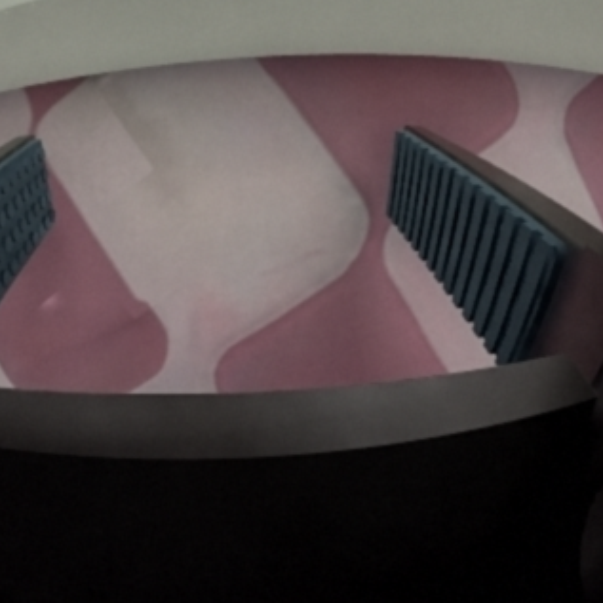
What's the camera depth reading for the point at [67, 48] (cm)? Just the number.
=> 9
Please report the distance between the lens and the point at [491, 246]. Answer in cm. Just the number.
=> 7
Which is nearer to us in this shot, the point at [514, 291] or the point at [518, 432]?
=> point at [518, 432]
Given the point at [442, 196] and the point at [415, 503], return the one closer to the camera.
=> point at [415, 503]
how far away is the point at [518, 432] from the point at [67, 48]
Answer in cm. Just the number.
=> 12
